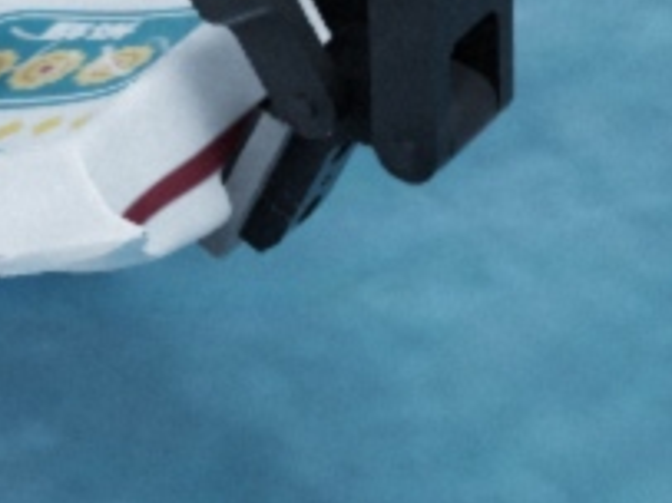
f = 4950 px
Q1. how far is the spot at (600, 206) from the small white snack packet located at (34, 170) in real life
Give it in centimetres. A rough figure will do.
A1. About 17 cm.

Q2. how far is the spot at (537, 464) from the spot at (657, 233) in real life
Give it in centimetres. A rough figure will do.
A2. About 7 cm.

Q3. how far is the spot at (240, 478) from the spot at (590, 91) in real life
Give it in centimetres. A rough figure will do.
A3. About 14 cm.

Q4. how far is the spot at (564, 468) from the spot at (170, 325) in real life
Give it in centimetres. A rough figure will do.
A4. About 8 cm.

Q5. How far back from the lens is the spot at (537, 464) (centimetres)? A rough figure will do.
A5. About 87 cm.

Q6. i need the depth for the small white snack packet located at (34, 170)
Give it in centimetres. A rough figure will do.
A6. About 79 cm.

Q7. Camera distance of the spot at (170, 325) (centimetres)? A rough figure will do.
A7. About 91 cm.

